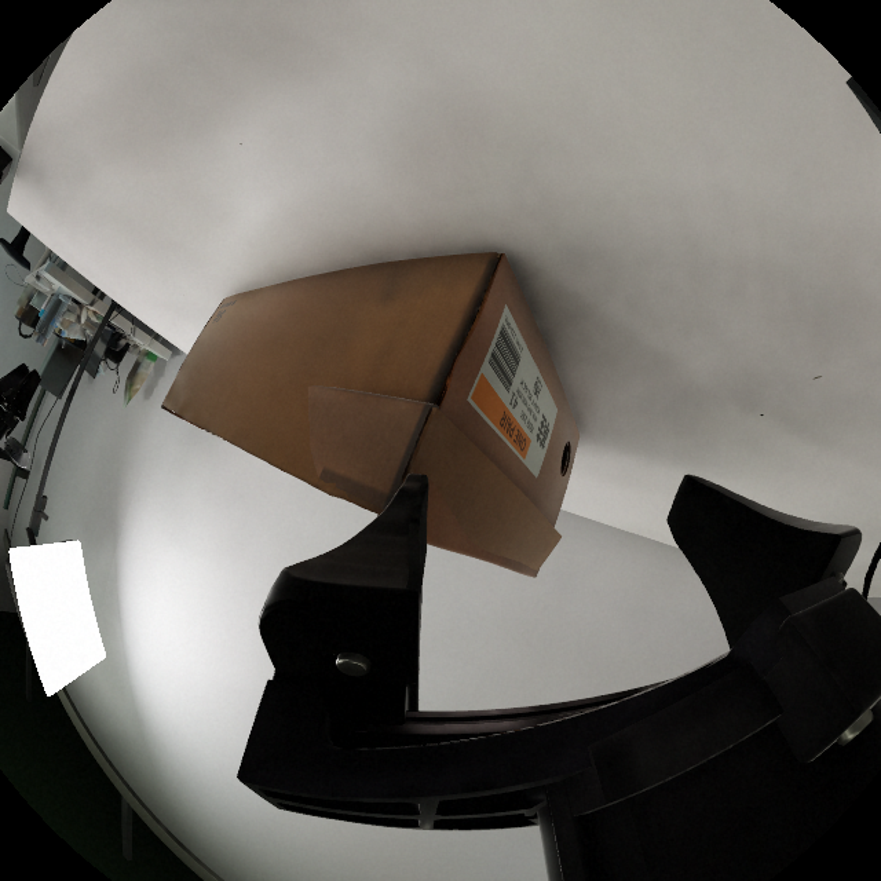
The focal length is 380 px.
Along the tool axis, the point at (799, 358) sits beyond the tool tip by 0.5 in.
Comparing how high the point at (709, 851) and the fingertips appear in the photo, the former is lower.
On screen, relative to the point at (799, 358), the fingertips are lower.
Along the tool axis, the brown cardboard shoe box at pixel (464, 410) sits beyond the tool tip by 1.5 in.
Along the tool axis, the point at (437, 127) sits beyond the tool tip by 1.4 in.
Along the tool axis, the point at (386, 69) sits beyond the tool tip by 0.8 in.
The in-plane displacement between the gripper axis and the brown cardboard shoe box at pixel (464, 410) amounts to 1.2 in to the left and 0.7 in up.
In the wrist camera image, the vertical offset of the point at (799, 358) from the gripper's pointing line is 2.2 in up.
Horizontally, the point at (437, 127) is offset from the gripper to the left.
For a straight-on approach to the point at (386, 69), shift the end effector 2.3 in to the left and 5.8 in up.
